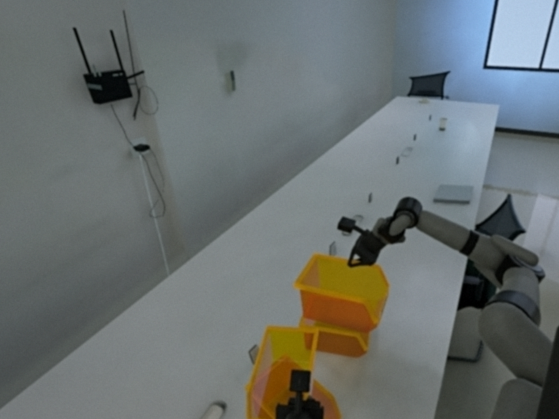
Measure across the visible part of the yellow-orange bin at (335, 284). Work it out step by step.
Actual size ≈ 25.0 cm
Edge pixels: (296, 280), (386, 302)
Apparent size = √((386 - 296)² + (302 - 280)²) = 93 px
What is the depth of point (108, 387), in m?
1.16
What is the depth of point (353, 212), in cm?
208.5
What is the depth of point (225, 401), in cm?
110.8
